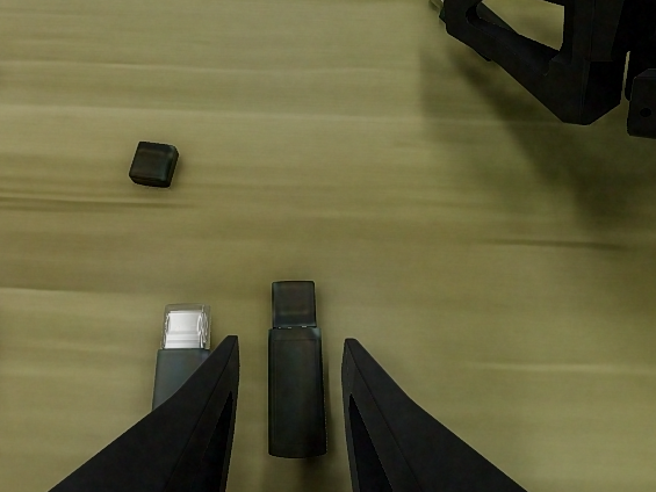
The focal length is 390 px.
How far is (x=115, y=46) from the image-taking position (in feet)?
0.602

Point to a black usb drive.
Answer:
(295, 426)

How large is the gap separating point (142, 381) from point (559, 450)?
0.482 feet

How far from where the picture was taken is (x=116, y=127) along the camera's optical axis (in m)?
0.168

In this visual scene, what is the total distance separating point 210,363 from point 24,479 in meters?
0.097

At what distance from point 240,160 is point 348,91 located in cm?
6.3

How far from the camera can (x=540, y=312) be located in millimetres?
158

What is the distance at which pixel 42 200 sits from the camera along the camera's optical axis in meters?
0.152

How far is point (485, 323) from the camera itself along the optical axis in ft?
0.505

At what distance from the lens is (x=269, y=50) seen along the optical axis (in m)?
0.191

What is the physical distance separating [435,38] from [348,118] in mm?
67

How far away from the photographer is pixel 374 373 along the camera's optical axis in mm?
86

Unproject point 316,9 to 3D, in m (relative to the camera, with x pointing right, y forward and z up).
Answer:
(-0.007, 0.203, 0.124)

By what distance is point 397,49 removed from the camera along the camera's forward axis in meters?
0.198

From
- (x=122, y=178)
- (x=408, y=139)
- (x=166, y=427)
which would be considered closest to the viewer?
(x=166, y=427)

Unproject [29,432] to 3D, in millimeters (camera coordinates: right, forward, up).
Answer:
(-104, 123, -65)

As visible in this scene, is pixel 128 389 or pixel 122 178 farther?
pixel 122 178

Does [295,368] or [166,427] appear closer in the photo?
[166,427]
